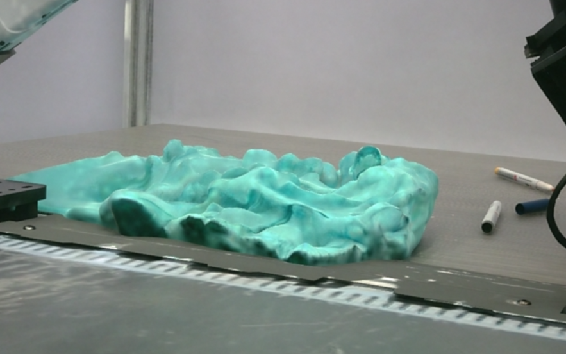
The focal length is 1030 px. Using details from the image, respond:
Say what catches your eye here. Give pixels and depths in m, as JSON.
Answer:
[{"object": "white pen", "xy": [516, 176], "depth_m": 1.115}, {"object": "blue pen cap", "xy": [534, 204], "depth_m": 0.923}, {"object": "turquoise cloth", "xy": [134, 200], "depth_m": 0.742}]

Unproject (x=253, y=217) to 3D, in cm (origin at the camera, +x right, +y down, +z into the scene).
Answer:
(-2.1, 2.9, 72.4)

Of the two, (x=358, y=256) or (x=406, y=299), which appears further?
(x=358, y=256)

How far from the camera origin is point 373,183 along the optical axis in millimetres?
745

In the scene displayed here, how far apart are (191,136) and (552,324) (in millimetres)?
925

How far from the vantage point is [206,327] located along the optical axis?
52.6 centimetres

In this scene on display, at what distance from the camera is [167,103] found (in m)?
1.63

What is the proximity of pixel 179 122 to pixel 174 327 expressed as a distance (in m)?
1.12

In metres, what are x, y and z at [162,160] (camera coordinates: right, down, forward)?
(-0.104, -0.015, 0.888)

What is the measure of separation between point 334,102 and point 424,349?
40.30 inches

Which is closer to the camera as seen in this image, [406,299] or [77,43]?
[406,299]

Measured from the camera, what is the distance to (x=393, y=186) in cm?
74.4

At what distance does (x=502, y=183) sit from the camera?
1.12 m

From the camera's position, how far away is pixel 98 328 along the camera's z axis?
0.52 m

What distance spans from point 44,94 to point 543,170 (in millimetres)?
689

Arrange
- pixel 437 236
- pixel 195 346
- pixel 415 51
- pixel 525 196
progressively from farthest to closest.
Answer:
pixel 415 51
pixel 525 196
pixel 437 236
pixel 195 346

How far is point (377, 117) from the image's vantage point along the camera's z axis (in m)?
1.48

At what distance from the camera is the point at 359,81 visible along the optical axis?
148.9 centimetres
